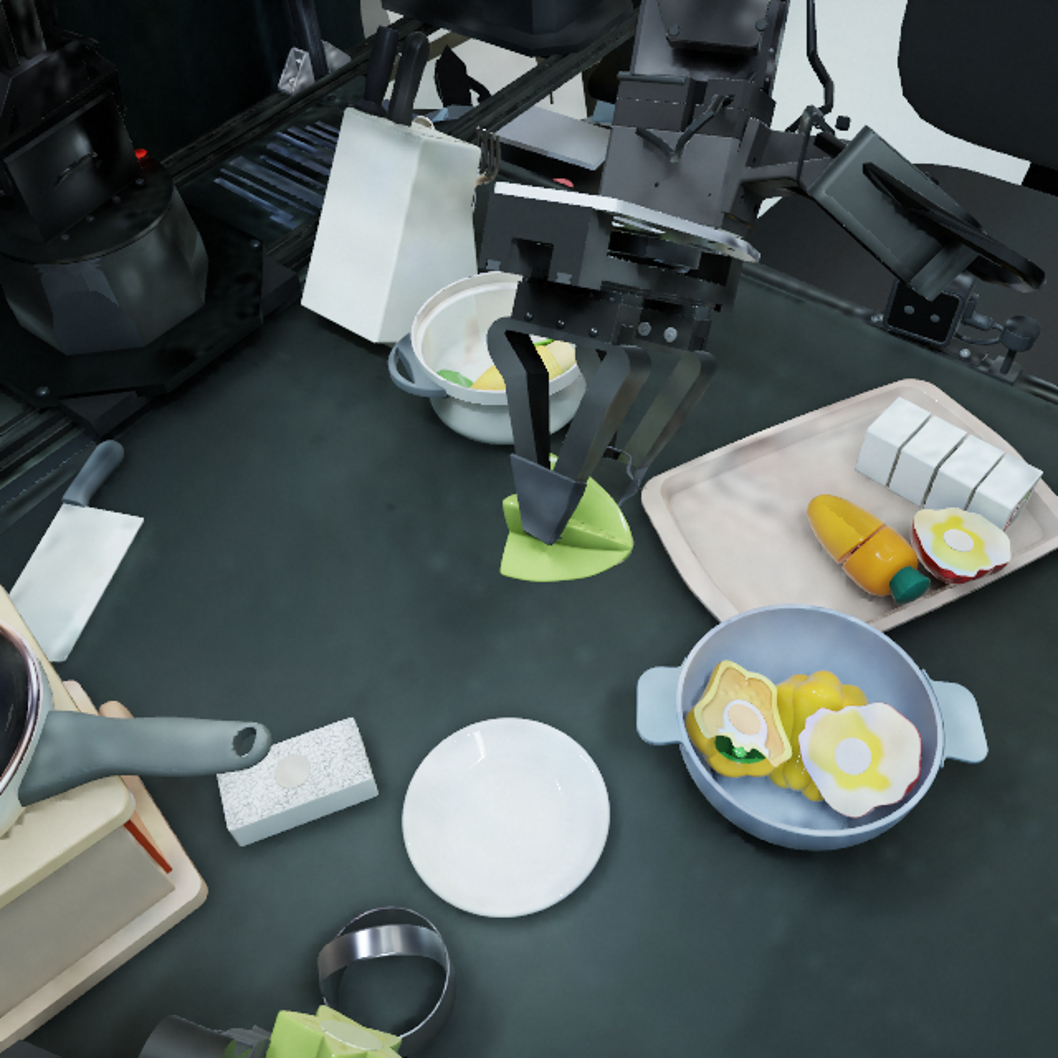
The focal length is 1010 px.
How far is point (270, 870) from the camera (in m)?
0.485
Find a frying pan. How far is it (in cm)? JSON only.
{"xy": [66, 736], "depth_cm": 37.2}
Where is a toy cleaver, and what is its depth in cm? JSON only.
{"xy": [73, 559], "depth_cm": 60.3}
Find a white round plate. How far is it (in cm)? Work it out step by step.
Pixel: (501, 781)
Edge pixels: (433, 891), (578, 745)
Size in pixels = sqrt((578 - 433)**2 + (891 - 745)**2) = 206 px
True size ~ 9.9 cm
Depth = focal length * true size / size in pixels = 1010 * 9.9 / 206 = 48.5 cm
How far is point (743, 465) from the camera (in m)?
0.628
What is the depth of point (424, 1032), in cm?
41.8
